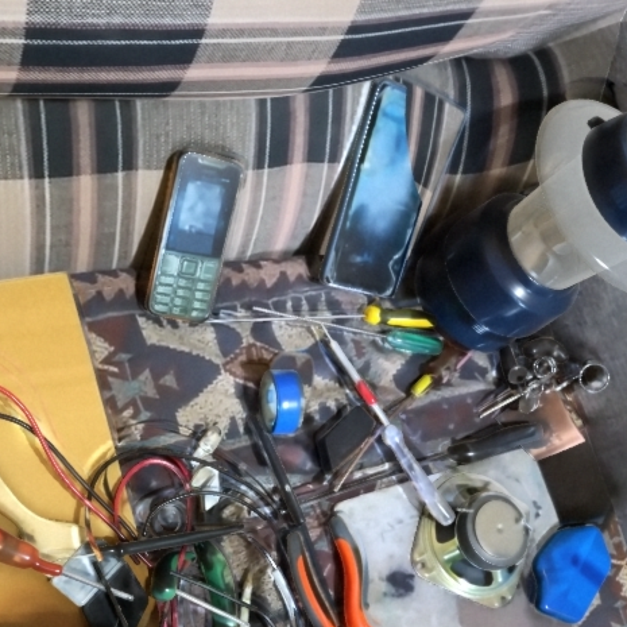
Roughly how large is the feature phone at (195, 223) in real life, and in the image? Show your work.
Actual size ≈ 12.0 cm
Edge pixels: (173, 319), (213, 153)
Size in the image = √((213 - 173)² + (319 - 153)²) = 171 px
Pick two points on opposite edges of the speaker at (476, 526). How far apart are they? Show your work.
Actual size ≈ 10.2 cm
Edge pixels: (454, 593), (492, 479)
Size in the image = √((492 - 454)² + (593 - 479)²) = 120 px
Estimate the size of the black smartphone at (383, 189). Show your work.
Actual size ≈ 13.8 cm
Edge pixels: (355, 291), (404, 118)
Size in the image = √((404 - 355)² + (291 - 118)²) = 180 px
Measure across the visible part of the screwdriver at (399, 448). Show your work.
Actual size ≈ 17.0 cm
Edge pixels: (330, 343), (449, 524)
Size in the image = √((449 - 330)² + (524 - 343)²) = 217 px
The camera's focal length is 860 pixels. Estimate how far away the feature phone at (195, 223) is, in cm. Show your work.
Distance = focal length · actual size / size in the image = 860 · 12.0 / 171 = 60.4 cm
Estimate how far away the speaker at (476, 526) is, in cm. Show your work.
Distance = focal length · actual size / size in the image = 860 · 10.2 / 120 = 73.1 cm
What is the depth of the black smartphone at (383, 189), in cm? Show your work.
Distance = focal length · actual size / size in the image = 860 · 13.8 / 180 = 65.9 cm
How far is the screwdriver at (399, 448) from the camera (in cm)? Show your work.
Distance = focal length · actual size / size in the image = 860 · 17.0 / 217 = 67.4 cm
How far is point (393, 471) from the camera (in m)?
0.685
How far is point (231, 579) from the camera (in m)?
0.603
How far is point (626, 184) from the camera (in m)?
0.569
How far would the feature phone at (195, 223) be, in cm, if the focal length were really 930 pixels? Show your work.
Distance = focal length · actual size / size in the image = 930 · 12.0 / 171 = 65.3 cm
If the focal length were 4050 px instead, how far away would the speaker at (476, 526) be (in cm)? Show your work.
Distance = focal length · actual size / size in the image = 4050 · 10.2 / 120 = 344.2 cm
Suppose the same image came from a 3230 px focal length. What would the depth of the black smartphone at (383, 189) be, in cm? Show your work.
Distance = focal length · actual size / size in the image = 3230 · 13.8 / 180 = 247.6 cm
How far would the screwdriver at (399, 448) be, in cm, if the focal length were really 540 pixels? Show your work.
Distance = focal length · actual size / size in the image = 540 · 17.0 / 217 = 42.3 cm
